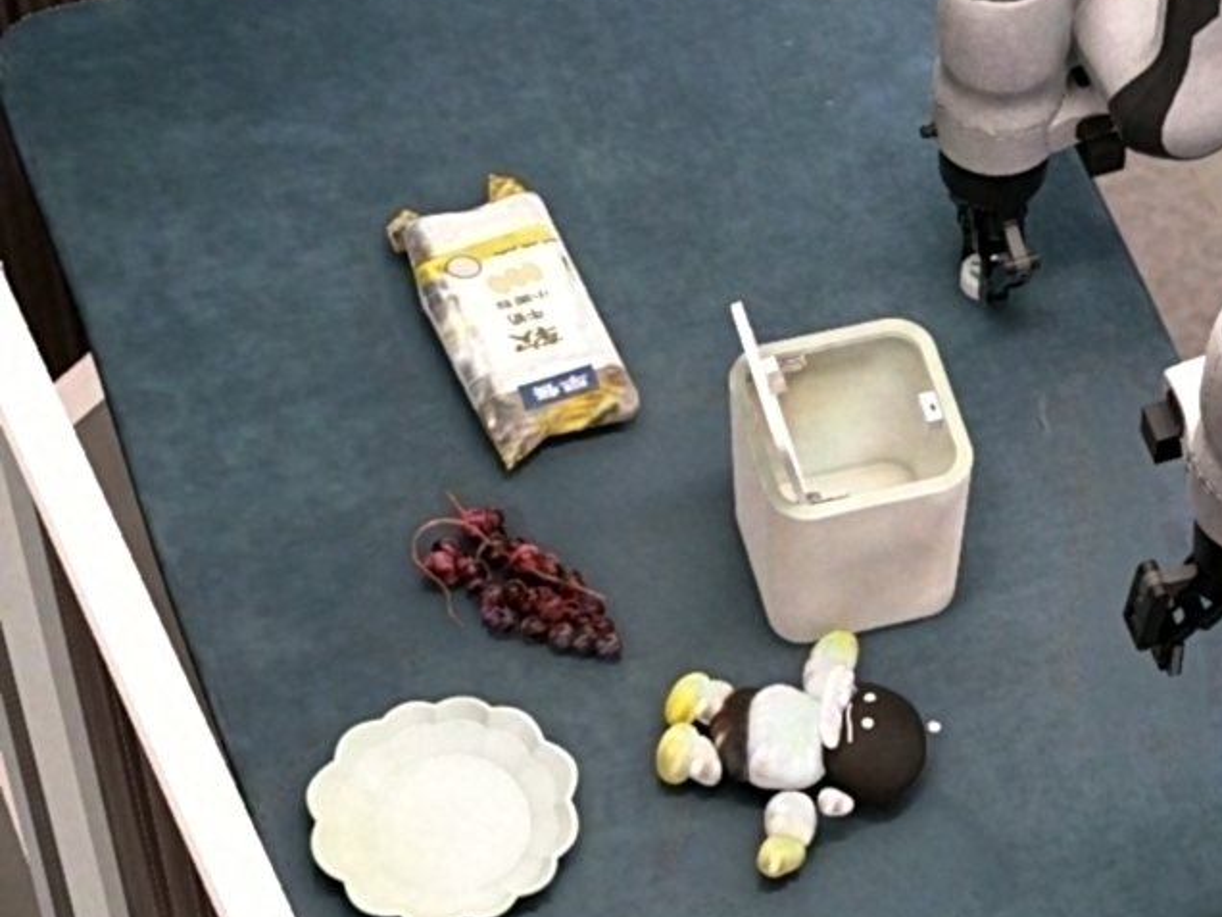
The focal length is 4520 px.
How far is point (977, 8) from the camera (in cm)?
288.8
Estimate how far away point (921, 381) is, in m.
2.999
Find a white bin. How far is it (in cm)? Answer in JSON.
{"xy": [804, 418], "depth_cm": 302.2}
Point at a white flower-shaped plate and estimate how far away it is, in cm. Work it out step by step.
Pixel: (381, 808)
Opposite edges: (315, 827), (570, 800)
Apparent size = √((570 - 315)² + (827 - 800)²) = 256 px
Physical size ≈ 16.3 cm
Distance = focal length × physical size / apparent size = 4520 × 16.3 / 256 = 287.8 cm
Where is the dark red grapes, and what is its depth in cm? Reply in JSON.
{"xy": [442, 562], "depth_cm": 299.6}
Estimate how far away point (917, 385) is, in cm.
300.7
